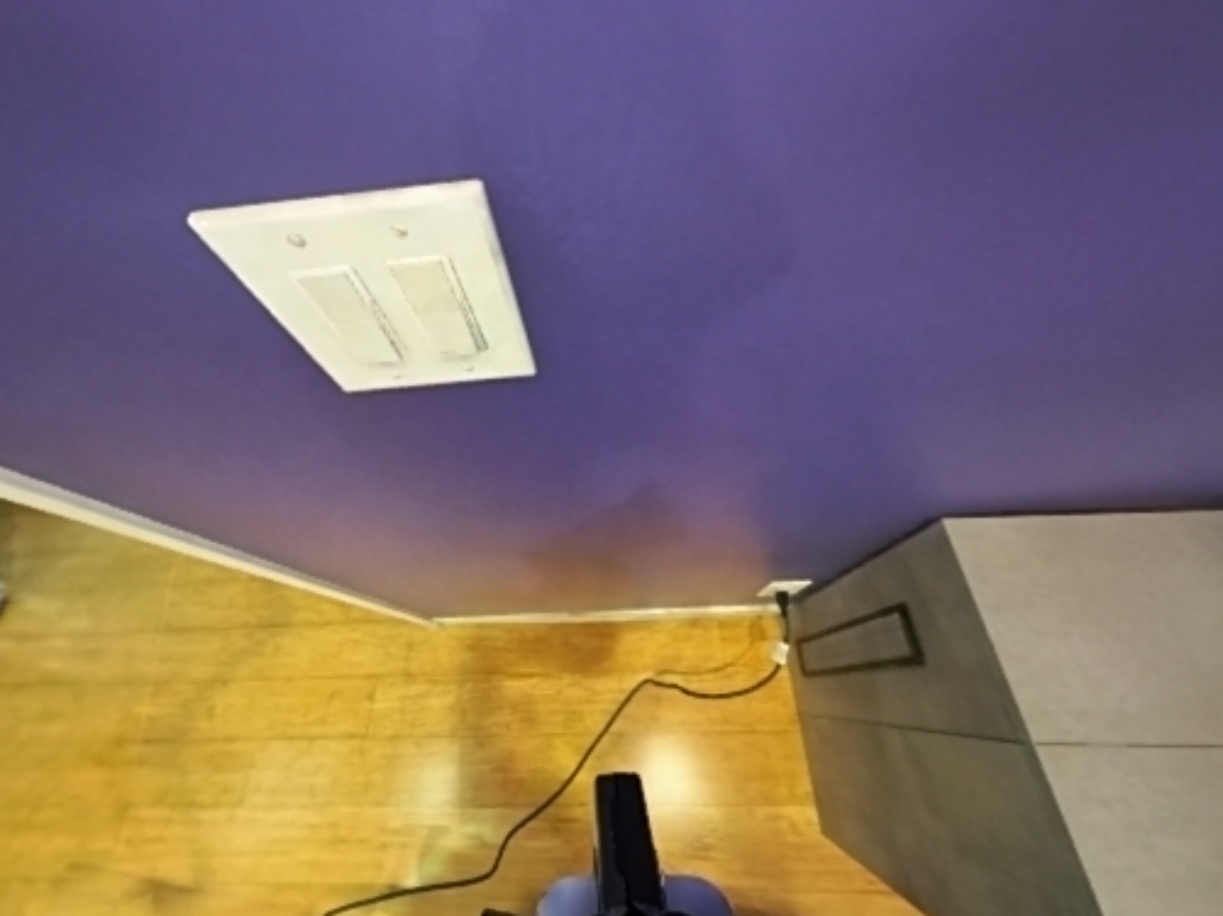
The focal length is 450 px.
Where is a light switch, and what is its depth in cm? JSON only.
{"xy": [364, 345], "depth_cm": 25.3}
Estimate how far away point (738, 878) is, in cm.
95.1
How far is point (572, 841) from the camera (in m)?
1.01
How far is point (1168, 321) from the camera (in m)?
0.27
